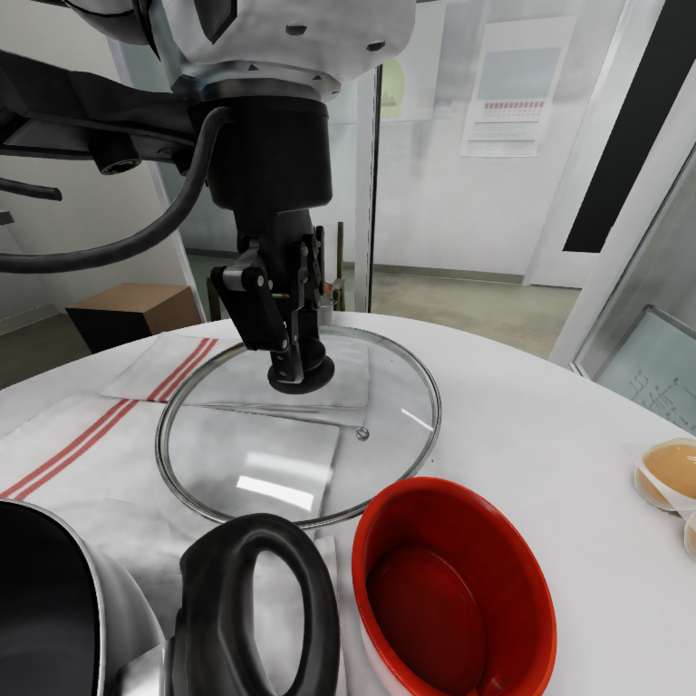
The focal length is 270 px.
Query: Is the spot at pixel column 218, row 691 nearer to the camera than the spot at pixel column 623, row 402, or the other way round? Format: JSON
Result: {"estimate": "spot at pixel column 218, row 691"}
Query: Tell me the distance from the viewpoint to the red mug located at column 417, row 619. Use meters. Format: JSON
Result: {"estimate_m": 0.173}
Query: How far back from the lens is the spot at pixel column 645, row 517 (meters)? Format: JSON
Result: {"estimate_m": 0.226}
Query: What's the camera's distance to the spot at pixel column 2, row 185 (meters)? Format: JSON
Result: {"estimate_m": 0.113}
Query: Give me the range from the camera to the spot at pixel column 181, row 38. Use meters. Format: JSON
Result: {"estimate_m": 0.105}
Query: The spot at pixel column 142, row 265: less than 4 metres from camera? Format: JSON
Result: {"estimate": true}
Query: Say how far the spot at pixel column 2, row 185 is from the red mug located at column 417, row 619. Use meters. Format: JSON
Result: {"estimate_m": 0.309}
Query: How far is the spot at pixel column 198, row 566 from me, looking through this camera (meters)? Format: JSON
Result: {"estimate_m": 0.111}
